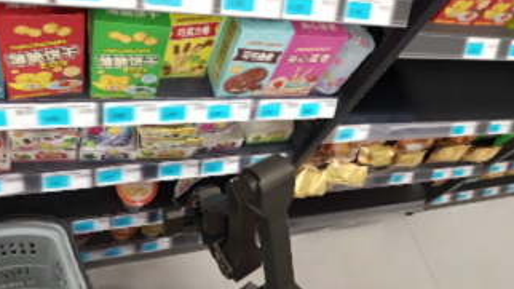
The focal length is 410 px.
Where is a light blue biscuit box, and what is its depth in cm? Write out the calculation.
Pixel: (232, 74)
Edges: (216, 46), (276, 67)
Size in the image = √((276 − 216)² + (67 − 46)²) = 64 px
True size ≈ 9.8 cm
Depth = focal length × true size ÷ size in the image = 410 × 9.8 ÷ 64 = 62.8 cm
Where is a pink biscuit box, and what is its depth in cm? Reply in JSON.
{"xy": [299, 55], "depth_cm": 63.5}
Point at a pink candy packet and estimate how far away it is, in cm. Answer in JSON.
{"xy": [48, 139], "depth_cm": 67.7}
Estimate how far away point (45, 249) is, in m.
0.932
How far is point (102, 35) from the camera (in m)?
0.507
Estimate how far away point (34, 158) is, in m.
0.734
